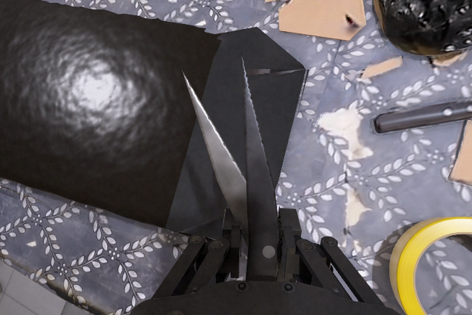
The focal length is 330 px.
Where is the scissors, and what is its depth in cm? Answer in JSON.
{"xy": [260, 221], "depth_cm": 15.5}
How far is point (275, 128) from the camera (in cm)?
34.7
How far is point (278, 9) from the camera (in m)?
0.401
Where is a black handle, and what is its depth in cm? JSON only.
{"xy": [471, 104], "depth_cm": 31.1}
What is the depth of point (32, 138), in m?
0.307
